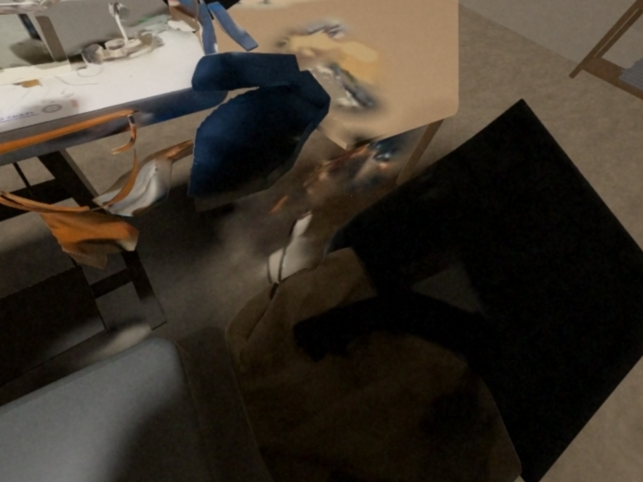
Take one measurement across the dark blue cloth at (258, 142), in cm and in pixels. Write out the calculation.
Actual size ~ 21.9 cm
Edge pixels: (256, 192), (262, 53)
Size in pixels = sqrt((262 - 256)**2 + (192 - 53)**2) = 139 px
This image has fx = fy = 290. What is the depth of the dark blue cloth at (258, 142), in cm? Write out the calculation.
Distance = focal length * actual size / size in pixels = 290 * 21.9 / 139 = 45.7 cm
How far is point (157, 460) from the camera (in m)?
0.53
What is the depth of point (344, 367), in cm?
54.0
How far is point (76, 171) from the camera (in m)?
0.69
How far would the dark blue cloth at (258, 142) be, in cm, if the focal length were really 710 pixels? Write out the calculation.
Distance = focal length * actual size / size in pixels = 710 * 21.9 / 139 = 111.9 cm
